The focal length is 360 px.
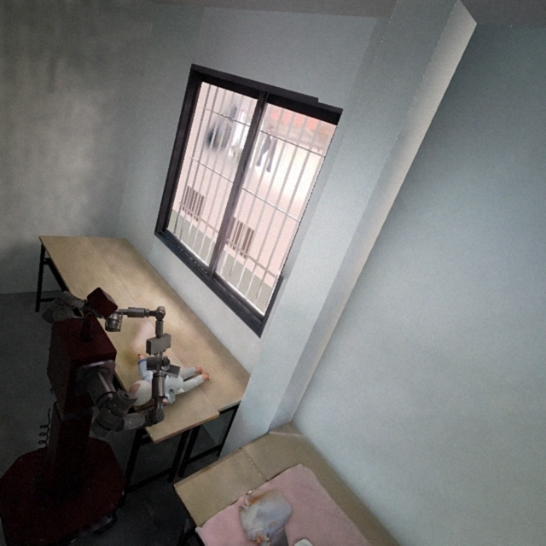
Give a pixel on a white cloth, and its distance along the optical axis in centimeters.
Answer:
(262, 522), 155.9 centimeters

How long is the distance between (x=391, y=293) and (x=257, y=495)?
1.129 metres

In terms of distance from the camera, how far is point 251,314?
2.483 metres

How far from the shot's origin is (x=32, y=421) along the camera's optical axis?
2429 millimetres

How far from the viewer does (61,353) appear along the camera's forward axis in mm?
1446

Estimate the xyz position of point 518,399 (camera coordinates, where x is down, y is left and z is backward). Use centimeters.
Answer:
(48.0, -93.0, -135.1)

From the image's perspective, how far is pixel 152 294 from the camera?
2941 millimetres

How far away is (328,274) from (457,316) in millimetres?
578

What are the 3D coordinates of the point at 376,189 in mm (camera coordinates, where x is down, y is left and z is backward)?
(-357, -445, -1531)

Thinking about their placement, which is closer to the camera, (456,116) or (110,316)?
(456,116)

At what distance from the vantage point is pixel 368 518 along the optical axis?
176.3cm

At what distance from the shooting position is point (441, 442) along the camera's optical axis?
5.105 feet

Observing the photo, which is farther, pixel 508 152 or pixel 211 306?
pixel 211 306

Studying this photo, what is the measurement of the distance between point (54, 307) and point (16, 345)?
172.9cm

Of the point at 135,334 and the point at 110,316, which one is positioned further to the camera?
the point at 135,334

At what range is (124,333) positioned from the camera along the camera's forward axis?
239.6cm

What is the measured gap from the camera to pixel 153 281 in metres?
3.152

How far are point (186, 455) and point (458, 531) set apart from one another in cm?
159.0
